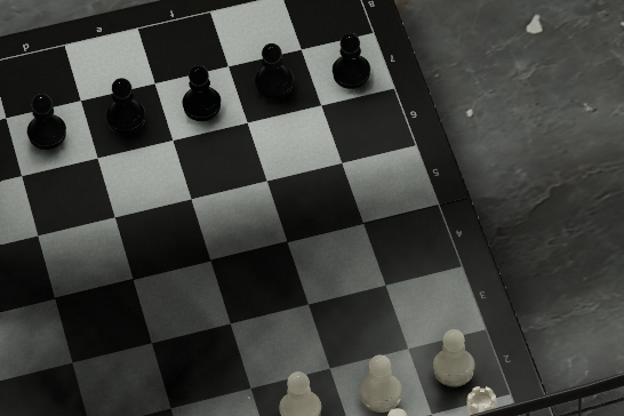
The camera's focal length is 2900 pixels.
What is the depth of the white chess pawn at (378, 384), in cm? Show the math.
Real span ≈ 1.5 cm
Edges: (360, 393), (395, 377)
Apparent span = sqrt((395 - 360)^2 + (393 - 377)^2) = 38 px
Depth = focal length * real span / apparent span = 2900 * 1.5 / 38 = 114.5 cm
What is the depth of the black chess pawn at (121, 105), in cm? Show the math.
Real span ≈ 1.4 cm
Edges: (109, 105), (142, 105)
Apparent span = 142 - 109 = 33 px
Depth = focal length * real span / apparent span = 2900 * 1.4 / 33 = 123.0 cm
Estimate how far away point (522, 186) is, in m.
1.20
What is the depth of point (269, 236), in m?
1.17
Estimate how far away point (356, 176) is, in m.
1.18
